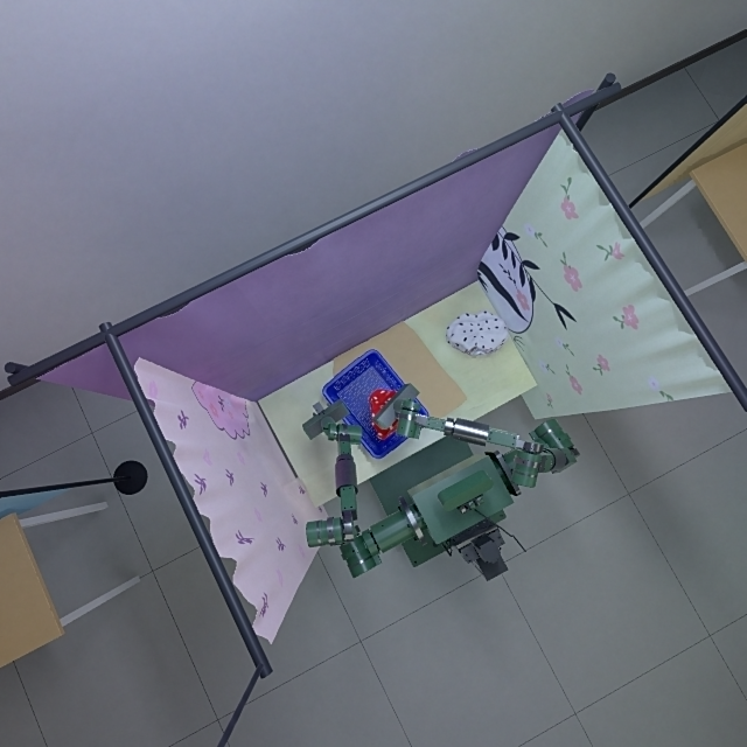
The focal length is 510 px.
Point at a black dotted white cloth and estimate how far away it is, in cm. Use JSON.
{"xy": [477, 327], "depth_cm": 200.6}
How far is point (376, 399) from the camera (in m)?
1.728
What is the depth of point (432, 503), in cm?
156.3
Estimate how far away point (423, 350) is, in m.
2.068
